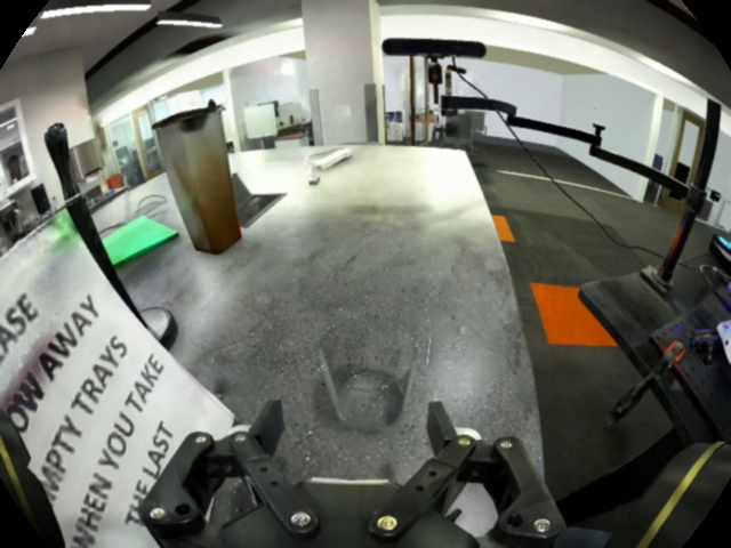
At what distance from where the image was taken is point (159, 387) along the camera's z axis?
0.594 feet

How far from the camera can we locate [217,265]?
0.512 m

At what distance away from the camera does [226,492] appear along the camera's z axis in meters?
0.192

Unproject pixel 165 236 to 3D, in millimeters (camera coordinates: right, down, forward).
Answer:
(-516, -96, 614)

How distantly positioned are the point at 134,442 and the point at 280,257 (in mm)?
414

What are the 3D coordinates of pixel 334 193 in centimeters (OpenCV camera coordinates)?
(-8.8, -22.7, 78.7)

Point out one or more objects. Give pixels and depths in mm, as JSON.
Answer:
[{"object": "tall tapered vase", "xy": [184, 144], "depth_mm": 397}, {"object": "green folder", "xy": [121, 247], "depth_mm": 598}, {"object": "clear cup", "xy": [387, 349], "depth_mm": 279}, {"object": "white power strip", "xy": [336, 158], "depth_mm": 1054}]

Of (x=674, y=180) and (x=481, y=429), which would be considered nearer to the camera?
(x=481, y=429)

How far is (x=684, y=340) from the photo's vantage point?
231mm

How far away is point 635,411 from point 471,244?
1590 mm

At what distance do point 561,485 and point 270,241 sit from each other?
4.762ft

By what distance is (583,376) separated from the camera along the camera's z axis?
123.5cm

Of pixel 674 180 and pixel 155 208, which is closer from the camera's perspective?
pixel 674 180

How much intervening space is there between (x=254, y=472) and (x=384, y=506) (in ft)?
0.157

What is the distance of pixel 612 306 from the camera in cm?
33.0

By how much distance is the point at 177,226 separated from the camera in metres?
0.696

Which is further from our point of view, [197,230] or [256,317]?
[197,230]

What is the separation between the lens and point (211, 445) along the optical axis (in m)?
0.099
